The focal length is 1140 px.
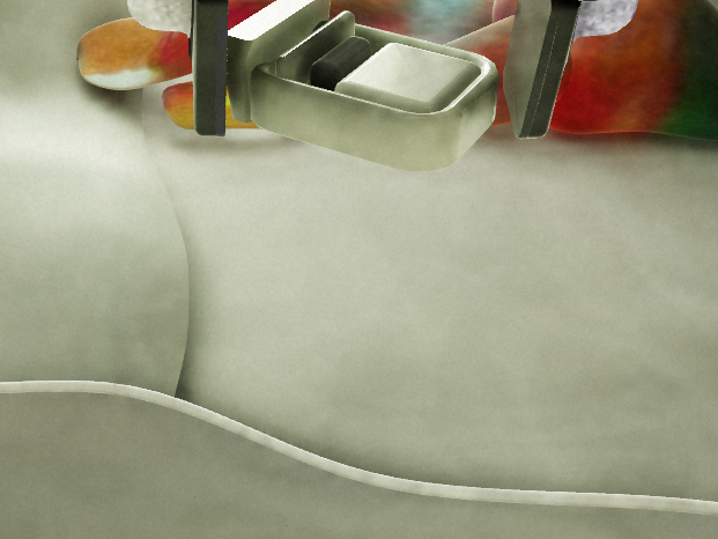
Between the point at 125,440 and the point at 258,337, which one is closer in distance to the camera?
the point at 125,440

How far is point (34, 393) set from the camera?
0.818 feet

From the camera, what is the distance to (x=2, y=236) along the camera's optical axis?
269 mm

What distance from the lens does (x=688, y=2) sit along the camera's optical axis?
1.099ft

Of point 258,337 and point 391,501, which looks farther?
point 258,337

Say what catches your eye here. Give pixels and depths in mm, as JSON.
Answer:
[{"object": "small rectangular holder", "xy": [367, 113], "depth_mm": 238}]

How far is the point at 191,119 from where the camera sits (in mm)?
329

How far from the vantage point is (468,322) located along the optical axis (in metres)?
0.285

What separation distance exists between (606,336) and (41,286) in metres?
0.138

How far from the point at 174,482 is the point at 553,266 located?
0.112 meters

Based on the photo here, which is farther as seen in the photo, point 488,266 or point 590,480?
point 488,266

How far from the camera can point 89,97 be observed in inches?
13.60

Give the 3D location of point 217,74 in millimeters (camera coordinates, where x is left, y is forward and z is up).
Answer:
(29, 230, 39)

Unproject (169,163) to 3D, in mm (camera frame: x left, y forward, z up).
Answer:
(54, 324, 30)

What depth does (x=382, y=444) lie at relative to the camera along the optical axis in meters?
0.270

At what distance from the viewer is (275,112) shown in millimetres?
249

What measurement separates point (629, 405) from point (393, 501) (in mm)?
68

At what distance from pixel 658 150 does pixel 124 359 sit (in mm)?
175
